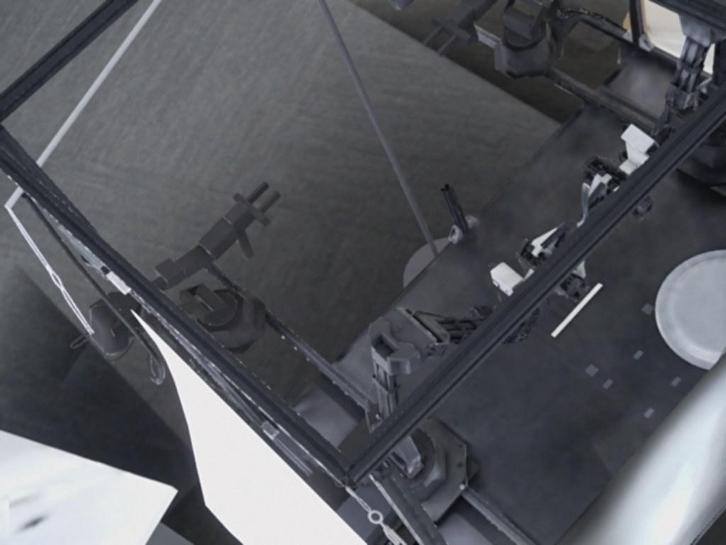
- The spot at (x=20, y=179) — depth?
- 126 cm
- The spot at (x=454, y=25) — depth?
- 221 cm
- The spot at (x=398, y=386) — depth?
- 173 cm
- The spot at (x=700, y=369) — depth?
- 198 cm
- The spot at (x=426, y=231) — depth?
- 290 cm
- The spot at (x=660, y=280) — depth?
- 210 cm
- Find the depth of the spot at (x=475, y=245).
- 227 cm
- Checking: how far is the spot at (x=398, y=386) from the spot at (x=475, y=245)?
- 62 cm
